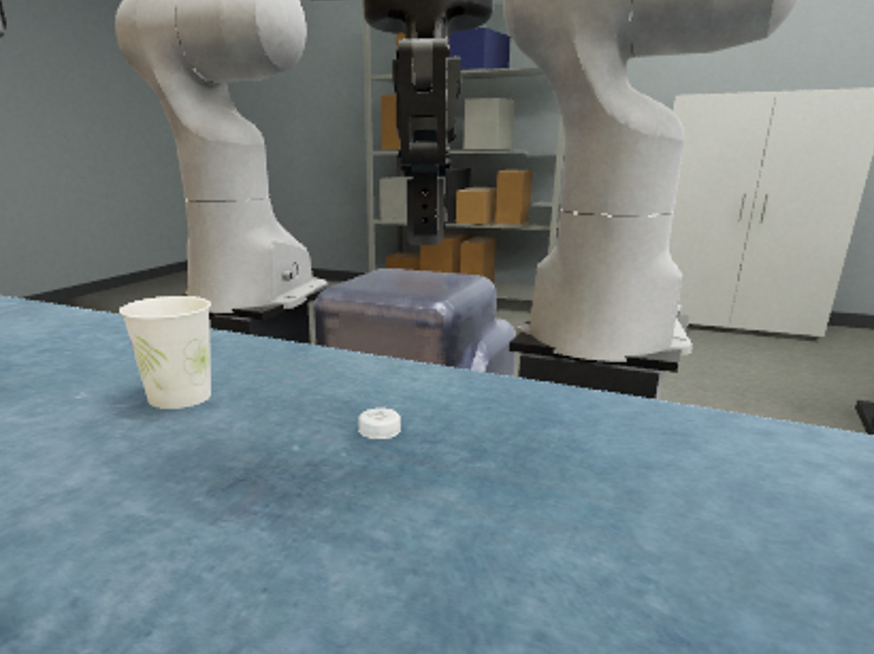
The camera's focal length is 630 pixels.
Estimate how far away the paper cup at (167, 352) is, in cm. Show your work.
True span ~ 5.9 cm
Endpoints: (134, 352), (208, 352)
Span in pixels = 208 - 134 = 74 px
Distance = focal length * true span / span in pixels = 630 * 5.9 / 74 = 50.2 cm
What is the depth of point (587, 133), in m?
0.593
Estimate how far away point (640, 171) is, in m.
0.585
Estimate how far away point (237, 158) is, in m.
0.790
